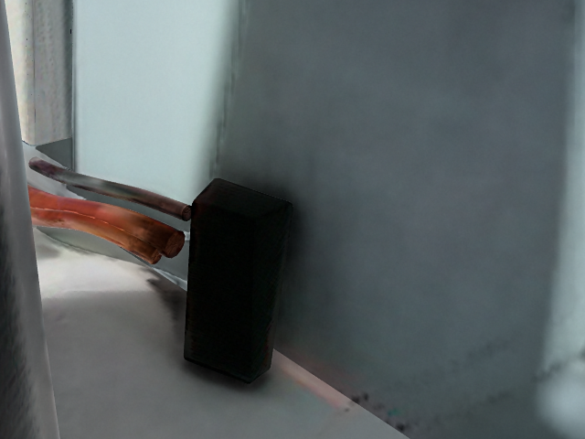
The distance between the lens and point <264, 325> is 18.7 centimetres.
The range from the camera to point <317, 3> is 16.3 centimetres.
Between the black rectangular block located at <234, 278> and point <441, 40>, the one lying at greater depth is the black rectangular block located at <234, 278>.
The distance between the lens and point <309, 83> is 17.1 centimetres.
